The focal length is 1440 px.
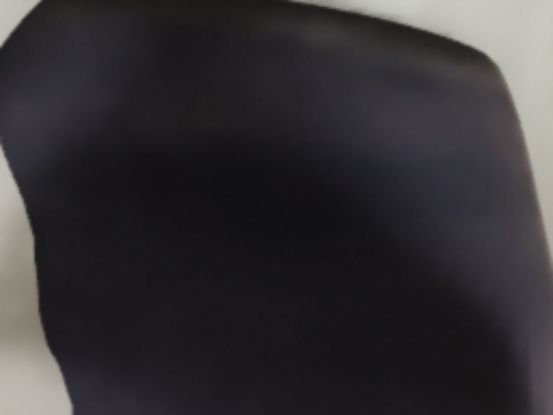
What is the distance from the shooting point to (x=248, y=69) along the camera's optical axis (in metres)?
0.143

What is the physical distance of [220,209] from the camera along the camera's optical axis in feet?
0.473

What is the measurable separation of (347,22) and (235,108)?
0.047 feet

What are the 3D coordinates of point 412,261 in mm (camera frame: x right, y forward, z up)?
(13, 144, -5)

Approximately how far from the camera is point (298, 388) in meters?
0.144

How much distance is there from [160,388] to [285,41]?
37mm

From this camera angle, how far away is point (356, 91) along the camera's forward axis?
0.144m

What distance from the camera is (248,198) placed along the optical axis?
0.472 ft

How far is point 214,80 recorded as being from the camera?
14.3 centimetres

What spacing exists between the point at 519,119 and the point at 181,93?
3.4 cm

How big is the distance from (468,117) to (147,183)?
33 millimetres

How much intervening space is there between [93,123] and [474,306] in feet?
0.138

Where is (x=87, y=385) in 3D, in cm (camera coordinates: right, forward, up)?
(-1.9, 14.7, -1.8)

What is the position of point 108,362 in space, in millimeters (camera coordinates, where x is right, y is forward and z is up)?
(-17, 146, -16)

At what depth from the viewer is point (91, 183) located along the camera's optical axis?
0.145 metres

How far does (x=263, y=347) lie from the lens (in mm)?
144

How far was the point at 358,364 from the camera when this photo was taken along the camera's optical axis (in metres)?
0.144

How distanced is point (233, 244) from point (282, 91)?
1.6cm
